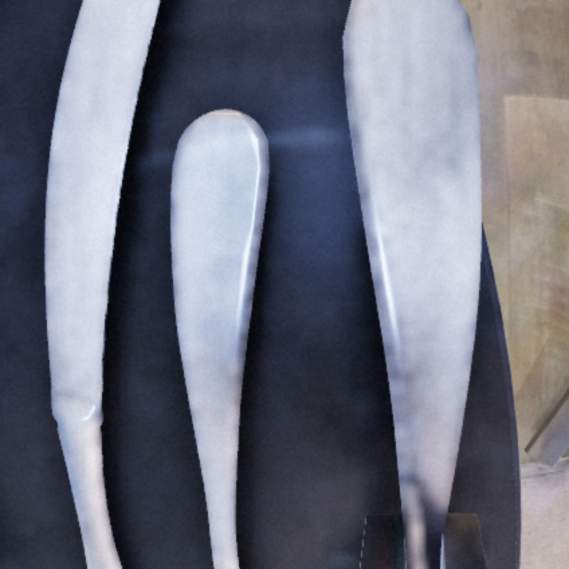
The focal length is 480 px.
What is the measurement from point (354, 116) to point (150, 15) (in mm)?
44

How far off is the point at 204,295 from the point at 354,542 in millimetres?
65

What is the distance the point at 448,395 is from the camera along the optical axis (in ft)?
0.200

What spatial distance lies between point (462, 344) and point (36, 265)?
82mm

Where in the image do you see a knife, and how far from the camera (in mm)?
(108, 46), 75 mm

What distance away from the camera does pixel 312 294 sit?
0.280 feet

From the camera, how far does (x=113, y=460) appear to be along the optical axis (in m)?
0.099

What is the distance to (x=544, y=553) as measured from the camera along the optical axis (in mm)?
891

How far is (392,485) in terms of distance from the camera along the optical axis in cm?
9.2

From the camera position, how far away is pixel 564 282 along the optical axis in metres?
0.768

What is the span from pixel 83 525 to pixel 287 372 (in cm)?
6.3

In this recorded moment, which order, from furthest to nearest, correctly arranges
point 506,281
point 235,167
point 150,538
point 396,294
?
1. point 506,281
2. point 150,538
3. point 235,167
4. point 396,294

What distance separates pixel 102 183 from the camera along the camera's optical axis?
0.262 feet

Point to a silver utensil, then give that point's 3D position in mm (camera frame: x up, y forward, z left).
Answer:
(428, 205), at (10, 59, -18)

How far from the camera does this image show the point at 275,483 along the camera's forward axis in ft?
0.311

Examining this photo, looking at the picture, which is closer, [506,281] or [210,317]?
[210,317]

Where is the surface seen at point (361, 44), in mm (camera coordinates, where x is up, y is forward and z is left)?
(32, 57, -8)

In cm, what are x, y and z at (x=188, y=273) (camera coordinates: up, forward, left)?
(0.2, 8.2, 1.7)

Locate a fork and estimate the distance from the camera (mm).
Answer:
[218,156], 79 mm

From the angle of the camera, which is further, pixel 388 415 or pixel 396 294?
pixel 388 415
